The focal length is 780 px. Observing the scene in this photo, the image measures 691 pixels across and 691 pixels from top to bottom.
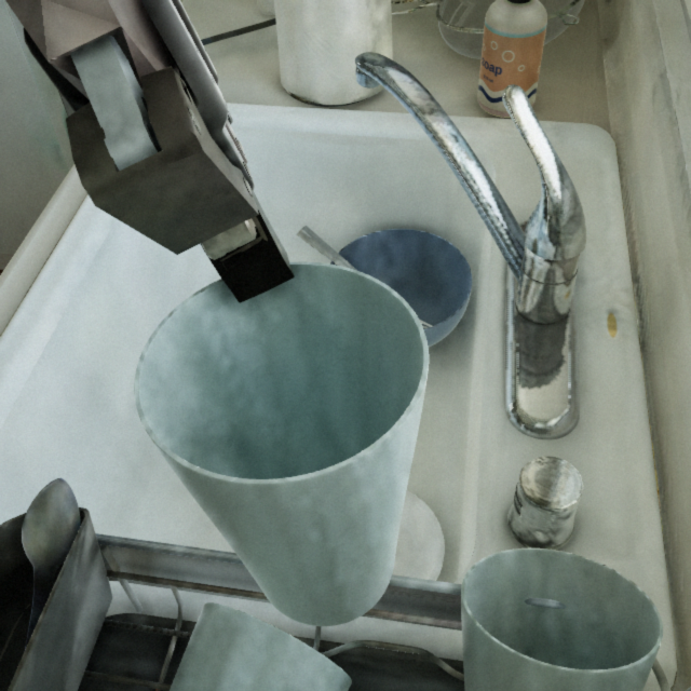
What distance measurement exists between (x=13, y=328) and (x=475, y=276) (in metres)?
0.529

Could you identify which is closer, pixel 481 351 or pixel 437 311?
pixel 481 351

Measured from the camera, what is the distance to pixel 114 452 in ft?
2.668

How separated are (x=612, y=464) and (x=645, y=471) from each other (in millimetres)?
23

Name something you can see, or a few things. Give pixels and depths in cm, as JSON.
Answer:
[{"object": "chrome air gap cap", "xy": [553, 519], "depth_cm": 50.7}, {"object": "blue-green cup", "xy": [265, 410], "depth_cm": 30.0}, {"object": "chrome faucet", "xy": [415, 104], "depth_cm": 66.3}]

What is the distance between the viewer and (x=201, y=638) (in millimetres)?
389

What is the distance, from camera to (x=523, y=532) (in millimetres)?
533

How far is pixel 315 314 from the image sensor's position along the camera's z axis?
276 millimetres

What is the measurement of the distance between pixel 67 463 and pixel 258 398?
1.652 feet

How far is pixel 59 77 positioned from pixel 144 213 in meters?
0.043

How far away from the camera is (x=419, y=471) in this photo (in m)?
0.802

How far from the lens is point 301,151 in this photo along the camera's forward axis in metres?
0.917

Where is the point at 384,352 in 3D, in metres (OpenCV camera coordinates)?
(0.014, 0.002, 0.268)

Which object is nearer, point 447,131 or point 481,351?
point 447,131

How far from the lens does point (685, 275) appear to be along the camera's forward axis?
604mm

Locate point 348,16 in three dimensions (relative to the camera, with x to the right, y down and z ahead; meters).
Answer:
(0.003, -0.360, 0.853)

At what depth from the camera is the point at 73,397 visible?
0.741 meters

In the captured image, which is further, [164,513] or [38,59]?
[164,513]
